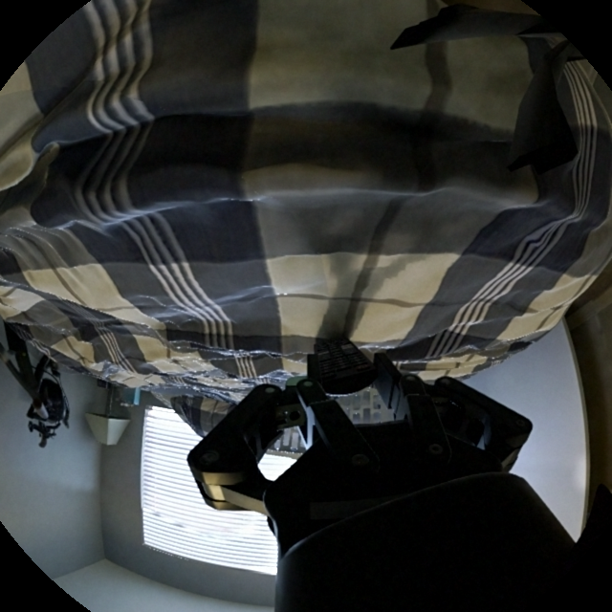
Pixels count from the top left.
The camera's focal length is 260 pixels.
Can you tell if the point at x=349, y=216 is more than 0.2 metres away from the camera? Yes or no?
No

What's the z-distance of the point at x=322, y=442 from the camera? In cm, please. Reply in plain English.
The point at x=322, y=442 lies at roughly 8.4 centimetres from the camera.

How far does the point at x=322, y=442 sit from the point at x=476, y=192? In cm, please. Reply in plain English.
The distance of the point at x=476, y=192 from the point at x=322, y=442 is about 14.4 centimetres.

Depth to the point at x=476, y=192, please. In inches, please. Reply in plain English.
The distance between the lens and the point at x=476, y=192 is 4.3 inches.

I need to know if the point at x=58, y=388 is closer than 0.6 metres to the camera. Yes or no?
No

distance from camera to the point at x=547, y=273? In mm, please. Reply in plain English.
The depth of the point at x=547, y=273 is 190 millimetres.

